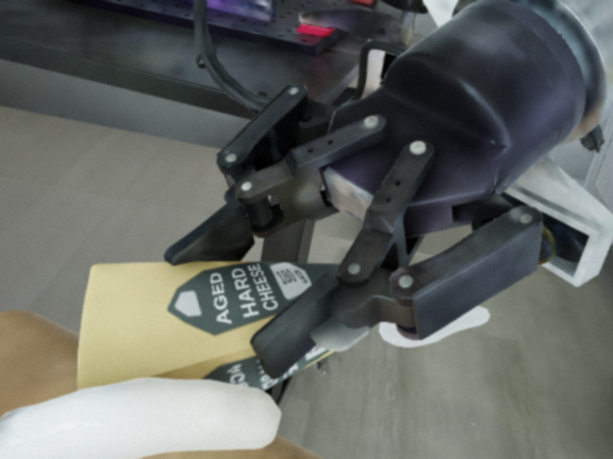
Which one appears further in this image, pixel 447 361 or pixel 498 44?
pixel 447 361

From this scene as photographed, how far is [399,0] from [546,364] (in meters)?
0.965

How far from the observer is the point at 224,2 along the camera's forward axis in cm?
70.3

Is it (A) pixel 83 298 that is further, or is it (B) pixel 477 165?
(A) pixel 83 298

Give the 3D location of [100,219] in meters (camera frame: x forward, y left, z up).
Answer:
(1.725, 0.536, 0.026)

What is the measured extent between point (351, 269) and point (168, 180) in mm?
1809

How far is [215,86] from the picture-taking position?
53.4 centimetres

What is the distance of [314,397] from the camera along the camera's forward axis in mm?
1268

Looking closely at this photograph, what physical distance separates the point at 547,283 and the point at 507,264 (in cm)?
166.4

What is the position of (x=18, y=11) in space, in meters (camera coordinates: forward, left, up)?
(0.646, 0.280, 0.213)

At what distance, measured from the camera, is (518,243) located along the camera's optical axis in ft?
0.725

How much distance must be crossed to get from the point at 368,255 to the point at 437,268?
0.026 m

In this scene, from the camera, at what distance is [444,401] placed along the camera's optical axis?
4.303 ft

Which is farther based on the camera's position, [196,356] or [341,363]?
[341,363]

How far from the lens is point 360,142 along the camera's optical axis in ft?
0.870

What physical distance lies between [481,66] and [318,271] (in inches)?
4.07

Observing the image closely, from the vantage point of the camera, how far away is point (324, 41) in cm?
67.2

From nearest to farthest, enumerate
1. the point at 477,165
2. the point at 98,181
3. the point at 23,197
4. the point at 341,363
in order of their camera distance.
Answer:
1. the point at 477,165
2. the point at 341,363
3. the point at 23,197
4. the point at 98,181

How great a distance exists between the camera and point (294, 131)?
0.993ft

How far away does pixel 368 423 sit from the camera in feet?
4.033

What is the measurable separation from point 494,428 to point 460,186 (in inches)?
44.86

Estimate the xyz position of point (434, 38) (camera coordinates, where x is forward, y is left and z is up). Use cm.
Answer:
(26.9, -5.3, 7.9)

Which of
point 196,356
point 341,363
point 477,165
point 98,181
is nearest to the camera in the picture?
point 196,356
